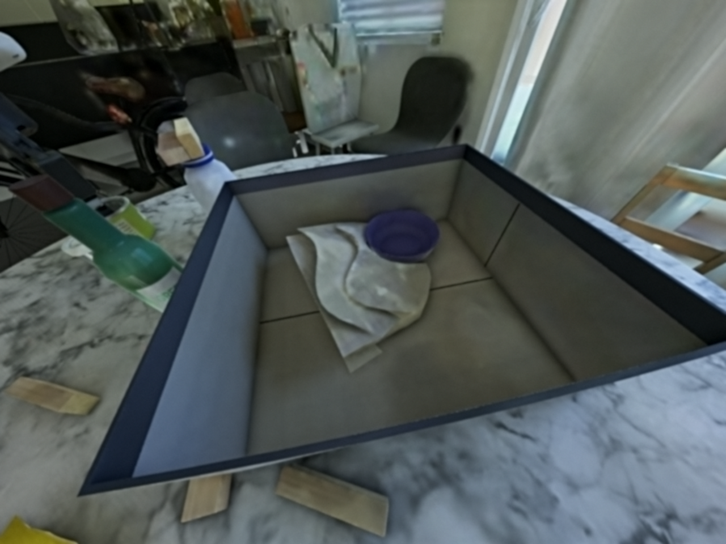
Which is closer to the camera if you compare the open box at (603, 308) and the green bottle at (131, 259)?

The open box.

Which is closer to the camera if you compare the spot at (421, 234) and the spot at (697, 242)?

The spot at (421, 234).

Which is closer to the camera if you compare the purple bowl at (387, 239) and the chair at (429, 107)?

The purple bowl.

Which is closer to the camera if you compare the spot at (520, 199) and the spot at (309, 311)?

The spot at (520, 199).

